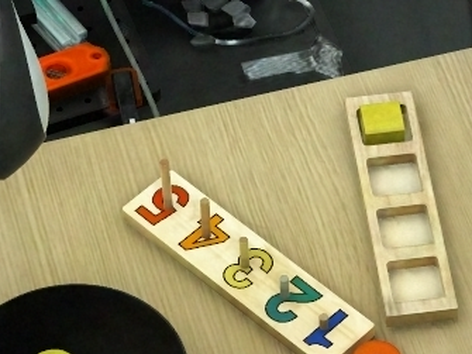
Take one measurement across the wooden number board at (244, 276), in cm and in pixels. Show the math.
True span: about 5.6 cm
Opposite edges: (225, 300), (270, 244)
Apparent span = sqrt((270 - 225)^2 + (300 - 244)^2) = 72 px
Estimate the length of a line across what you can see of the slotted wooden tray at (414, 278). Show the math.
True span: about 5.5 cm
Opposite edges: (365, 215), (435, 202)
Apparent span = sqrt((435 - 365)^2 + (215 - 202)^2) = 71 px
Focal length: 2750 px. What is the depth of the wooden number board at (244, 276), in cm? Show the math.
Depth = focal length * true span / apparent span = 2750 * 5.6 / 72 = 213.9 cm
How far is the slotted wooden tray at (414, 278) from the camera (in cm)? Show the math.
Depth = focal length * true span / apparent span = 2750 * 5.5 / 71 = 213.0 cm
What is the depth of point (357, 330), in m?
2.02
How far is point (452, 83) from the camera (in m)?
2.18
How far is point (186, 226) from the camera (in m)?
2.08
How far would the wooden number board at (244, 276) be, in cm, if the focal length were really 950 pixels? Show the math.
Depth = focal length * true span / apparent span = 950 * 5.6 / 72 = 73.9 cm
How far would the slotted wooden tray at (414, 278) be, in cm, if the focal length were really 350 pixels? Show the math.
Depth = focal length * true span / apparent span = 350 * 5.5 / 71 = 27.1 cm
